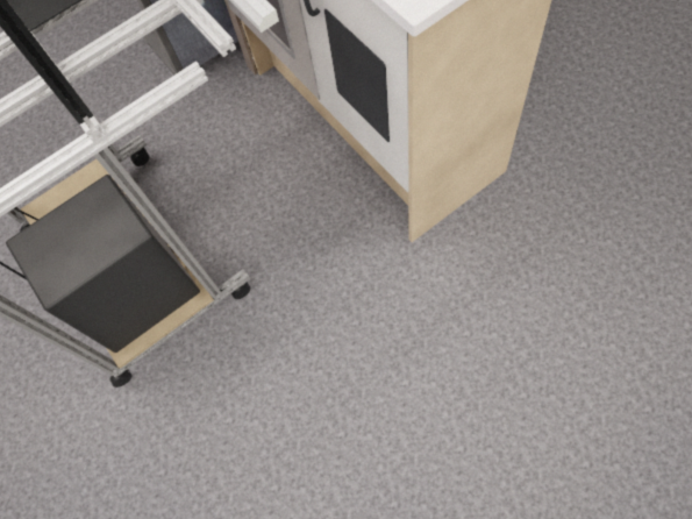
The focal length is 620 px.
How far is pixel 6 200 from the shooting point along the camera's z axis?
2.427 feet

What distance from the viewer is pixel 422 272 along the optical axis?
1.32 m

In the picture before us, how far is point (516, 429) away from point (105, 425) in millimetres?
813

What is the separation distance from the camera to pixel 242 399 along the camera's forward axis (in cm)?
124.4

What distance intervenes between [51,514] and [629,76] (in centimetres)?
156.3

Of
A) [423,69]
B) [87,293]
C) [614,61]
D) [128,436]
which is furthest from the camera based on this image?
[614,61]

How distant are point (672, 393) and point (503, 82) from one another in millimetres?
663

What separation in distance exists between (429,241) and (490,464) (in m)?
0.47

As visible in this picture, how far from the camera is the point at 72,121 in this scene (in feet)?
5.16

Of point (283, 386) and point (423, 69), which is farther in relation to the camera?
point (283, 386)

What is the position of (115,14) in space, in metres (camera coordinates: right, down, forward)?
(-0.632, -0.672, 1.710)

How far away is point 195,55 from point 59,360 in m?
0.80

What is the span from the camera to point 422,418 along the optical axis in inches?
47.13

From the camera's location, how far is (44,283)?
998 millimetres

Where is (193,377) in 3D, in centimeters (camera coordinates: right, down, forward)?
(-31.3, 24.3, 127.2)

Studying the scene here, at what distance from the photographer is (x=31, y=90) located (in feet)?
2.63

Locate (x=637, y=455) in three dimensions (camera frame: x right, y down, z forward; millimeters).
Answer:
(532, 357, 1135)

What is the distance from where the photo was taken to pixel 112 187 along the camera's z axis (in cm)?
105.9

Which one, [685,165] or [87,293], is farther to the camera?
[685,165]

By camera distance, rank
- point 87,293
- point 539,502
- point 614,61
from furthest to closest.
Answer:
1. point 614,61
2. point 539,502
3. point 87,293

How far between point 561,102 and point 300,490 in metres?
1.03

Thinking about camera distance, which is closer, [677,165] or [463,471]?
[463,471]

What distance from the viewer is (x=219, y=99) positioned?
1557 millimetres
